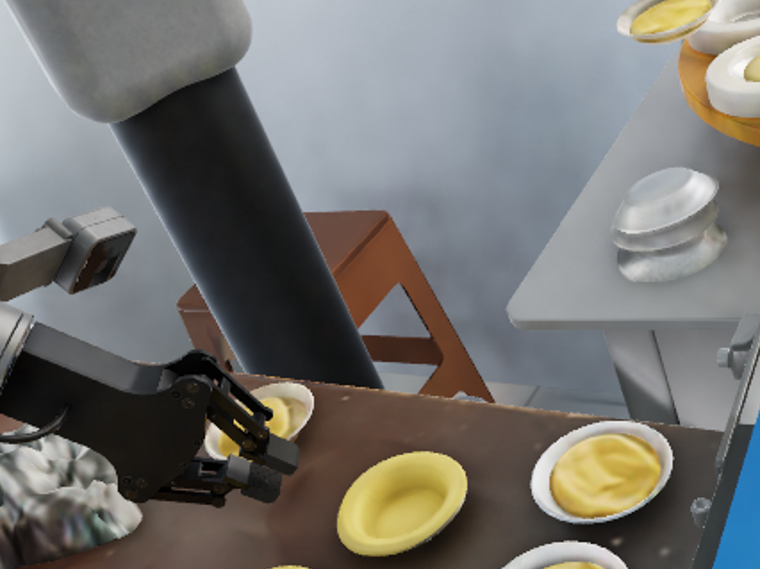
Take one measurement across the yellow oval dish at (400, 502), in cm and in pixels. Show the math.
True size ≈ 7.6 cm
Opposite edges: (353, 551), (447, 456)
Size in the image = √((447 - 353)² + (551 - 456)²) = 134 px
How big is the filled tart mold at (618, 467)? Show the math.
True size ≈ 7.5 cm
Opposite edges: (531, 489), (672, 454)
Size in the image = √((672 - 531)² + (489 - 454)²) = 145 px
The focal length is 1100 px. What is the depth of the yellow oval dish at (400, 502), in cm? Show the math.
Depth = focal length · true size / size in the image = 1100 · 7.6 / 134 = 62.4 cm
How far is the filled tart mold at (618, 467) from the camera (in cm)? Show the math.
Depth = focal length · true size / size in the image = 1100 · 7.5 / 145 = 56.9 cm
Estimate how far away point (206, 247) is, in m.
1.054
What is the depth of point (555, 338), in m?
1.956
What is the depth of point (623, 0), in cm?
149.3
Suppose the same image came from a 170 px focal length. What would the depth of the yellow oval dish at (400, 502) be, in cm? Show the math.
Depth = focal length · true size / size in the image = 170 · 7.6 / 134 = 9.6 cm
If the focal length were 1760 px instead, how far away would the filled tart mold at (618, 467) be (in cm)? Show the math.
Depth = focal length · true size / size in the image = 1760 · 7.5 / 145 = 91.0 cm
